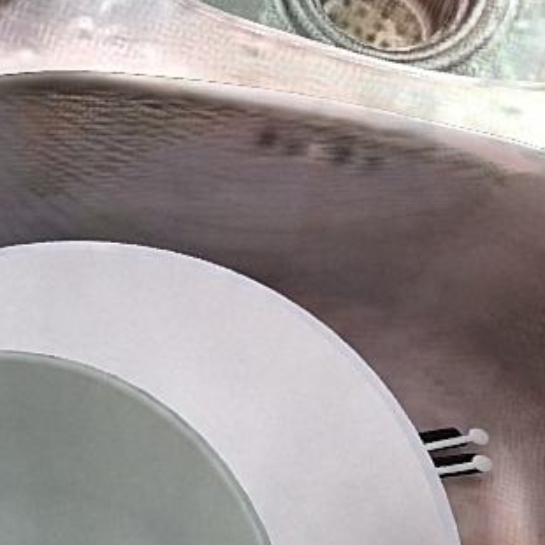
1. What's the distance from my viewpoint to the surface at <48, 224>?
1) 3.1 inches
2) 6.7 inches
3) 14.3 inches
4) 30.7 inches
3)
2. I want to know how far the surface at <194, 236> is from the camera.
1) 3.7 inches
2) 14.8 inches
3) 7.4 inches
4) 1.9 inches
2)
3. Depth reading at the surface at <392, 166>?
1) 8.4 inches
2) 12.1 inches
2)
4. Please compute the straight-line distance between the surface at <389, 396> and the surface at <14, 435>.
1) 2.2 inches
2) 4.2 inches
2)
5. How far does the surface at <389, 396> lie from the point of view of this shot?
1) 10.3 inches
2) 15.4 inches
1)
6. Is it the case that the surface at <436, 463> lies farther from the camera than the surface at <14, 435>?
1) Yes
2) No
1)
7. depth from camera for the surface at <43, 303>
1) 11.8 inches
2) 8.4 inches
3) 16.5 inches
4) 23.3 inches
1)
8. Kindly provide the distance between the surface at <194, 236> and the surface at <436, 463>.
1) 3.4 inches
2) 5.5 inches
2)
